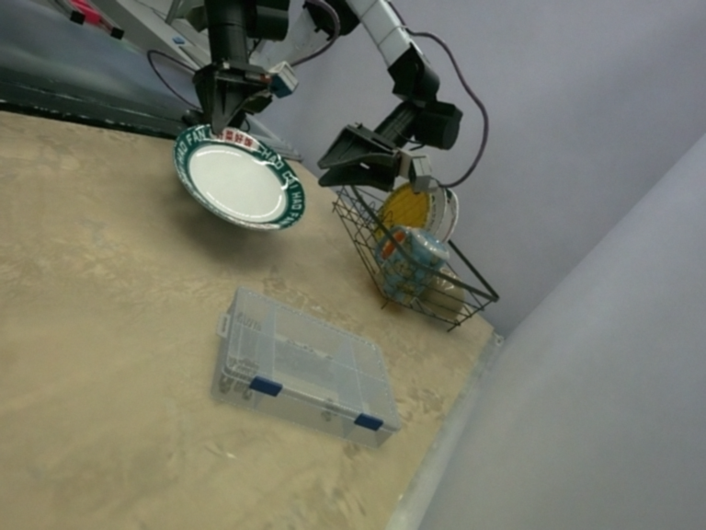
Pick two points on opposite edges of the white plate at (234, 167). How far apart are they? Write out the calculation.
Physical span: about 19.9 cm
Edge pixels: (178, 137), (300, 218)
Apparent span = sqrt((300 - 178)^2 + (218 - 137)^2) = 146 px
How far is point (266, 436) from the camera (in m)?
0.403
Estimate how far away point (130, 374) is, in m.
0.374
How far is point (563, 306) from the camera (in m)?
0.719
